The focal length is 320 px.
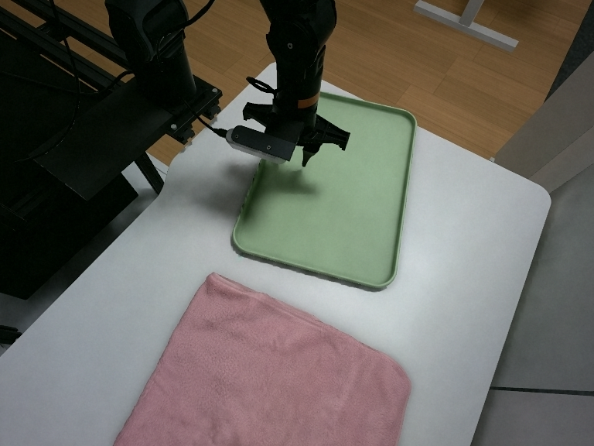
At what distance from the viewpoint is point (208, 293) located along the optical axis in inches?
18.49

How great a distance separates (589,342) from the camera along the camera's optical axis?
346 mm

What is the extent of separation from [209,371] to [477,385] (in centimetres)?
36.7

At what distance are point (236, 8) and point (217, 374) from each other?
2193 millimetres

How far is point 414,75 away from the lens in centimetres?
179.1

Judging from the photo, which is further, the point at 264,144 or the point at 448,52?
the point at 448,52

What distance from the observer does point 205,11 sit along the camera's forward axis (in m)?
0.294

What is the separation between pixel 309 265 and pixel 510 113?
1742 millimetres

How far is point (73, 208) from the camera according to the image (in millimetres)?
820

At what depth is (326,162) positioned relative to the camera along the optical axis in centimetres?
59.3

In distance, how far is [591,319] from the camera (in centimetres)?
36.2

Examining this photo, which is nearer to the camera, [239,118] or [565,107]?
[239,118]

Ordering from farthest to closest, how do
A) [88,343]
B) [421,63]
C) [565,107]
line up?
[421,63], [565,107], [88,343]

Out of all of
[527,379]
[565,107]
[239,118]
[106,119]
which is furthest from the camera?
[565,107]

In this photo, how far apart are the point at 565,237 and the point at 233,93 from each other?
1562 millimetres

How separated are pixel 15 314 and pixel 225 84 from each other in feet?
4.420

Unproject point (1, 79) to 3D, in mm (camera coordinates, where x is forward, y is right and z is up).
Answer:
(623, -570, 277)

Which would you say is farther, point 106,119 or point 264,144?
point 106,119

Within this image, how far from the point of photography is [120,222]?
963mm

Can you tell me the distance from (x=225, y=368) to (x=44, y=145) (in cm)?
43.8

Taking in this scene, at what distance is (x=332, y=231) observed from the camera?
53.4 cm

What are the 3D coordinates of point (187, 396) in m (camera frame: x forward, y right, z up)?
(0.414, -0.141, -0.223)

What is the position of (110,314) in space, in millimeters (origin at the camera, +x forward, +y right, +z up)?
(466, -270, -133)
